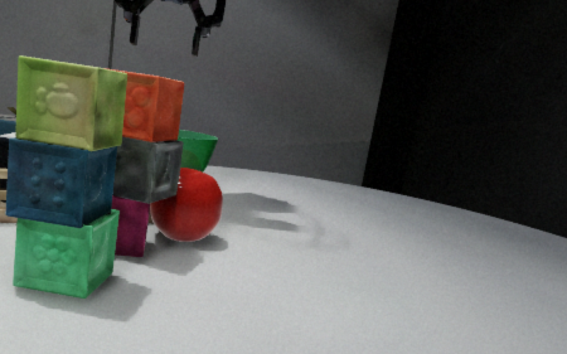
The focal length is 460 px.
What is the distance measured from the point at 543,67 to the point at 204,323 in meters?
1.151

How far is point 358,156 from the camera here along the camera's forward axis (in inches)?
71.42

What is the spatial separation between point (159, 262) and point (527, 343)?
12.30 inches

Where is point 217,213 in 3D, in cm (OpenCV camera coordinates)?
(-6.9, 3.8, 47.5)

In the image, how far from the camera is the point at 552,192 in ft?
3.527

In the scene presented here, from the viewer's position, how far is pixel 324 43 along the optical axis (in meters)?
1.722

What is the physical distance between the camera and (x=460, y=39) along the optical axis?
1595mm

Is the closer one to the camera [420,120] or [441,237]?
[441,237]

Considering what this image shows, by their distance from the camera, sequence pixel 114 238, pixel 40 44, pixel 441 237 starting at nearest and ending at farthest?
pixel 114 238 < pixel 441 237 < pixel 40 44

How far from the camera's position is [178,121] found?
42.9cm

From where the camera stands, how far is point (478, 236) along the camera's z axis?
0.776 meters

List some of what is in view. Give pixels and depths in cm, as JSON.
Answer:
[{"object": "round red fruit", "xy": [202, 204], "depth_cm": 45.5}, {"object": "light green block", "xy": [51, 115], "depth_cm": 29.6}, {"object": "blue block", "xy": [47, 185], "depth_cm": 30.1}]

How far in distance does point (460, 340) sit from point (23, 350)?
30.5cm

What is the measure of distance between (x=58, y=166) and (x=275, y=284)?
20.7cm

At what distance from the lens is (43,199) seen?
0.302m

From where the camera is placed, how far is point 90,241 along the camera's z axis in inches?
12.03

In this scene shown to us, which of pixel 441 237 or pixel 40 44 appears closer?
pixel 441 237

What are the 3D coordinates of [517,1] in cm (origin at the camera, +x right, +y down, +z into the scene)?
(62.0, -46.5, 132.6)
